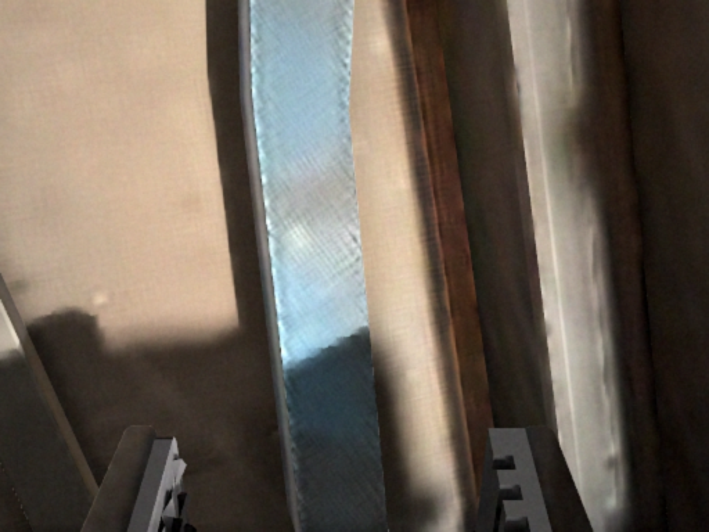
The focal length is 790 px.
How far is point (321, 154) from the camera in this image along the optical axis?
0.103m

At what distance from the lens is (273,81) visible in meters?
0.100

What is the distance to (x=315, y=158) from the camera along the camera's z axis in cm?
10.3

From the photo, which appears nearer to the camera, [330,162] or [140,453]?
[140,453]

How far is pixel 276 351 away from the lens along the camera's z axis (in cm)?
11.2

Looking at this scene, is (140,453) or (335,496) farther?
(335,496)

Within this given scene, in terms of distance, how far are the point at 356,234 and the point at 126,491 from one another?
45 mm

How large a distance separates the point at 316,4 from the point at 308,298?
0.125 feet

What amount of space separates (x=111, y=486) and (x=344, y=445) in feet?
0.130

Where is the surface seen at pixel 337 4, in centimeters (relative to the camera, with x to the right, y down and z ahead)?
(-0.2, -3.4, 10.1)

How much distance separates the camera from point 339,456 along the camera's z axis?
4.36 inches

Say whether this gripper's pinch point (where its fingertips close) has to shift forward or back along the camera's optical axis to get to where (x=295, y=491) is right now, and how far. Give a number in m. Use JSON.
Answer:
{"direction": "forward", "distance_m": 0.019}

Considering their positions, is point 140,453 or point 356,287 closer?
point 140,453

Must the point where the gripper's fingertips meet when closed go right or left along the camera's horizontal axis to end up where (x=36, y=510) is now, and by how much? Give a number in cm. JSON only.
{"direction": "left", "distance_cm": 4.4}

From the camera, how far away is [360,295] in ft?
0.353

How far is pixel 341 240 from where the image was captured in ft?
0.347

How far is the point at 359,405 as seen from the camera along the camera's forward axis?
0.110 metres

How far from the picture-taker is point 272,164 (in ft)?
0.335

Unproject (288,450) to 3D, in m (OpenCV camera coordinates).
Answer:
(-0.009, 0.027, 0.113)

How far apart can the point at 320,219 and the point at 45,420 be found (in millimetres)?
48

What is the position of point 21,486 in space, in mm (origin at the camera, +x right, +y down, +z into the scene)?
(-47, 31, 111)

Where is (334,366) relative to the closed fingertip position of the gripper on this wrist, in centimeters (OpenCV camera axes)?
(-0.1, -1.4, 1.7)

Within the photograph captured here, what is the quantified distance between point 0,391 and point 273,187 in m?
0.047

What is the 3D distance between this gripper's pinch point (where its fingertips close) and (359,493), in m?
0.021
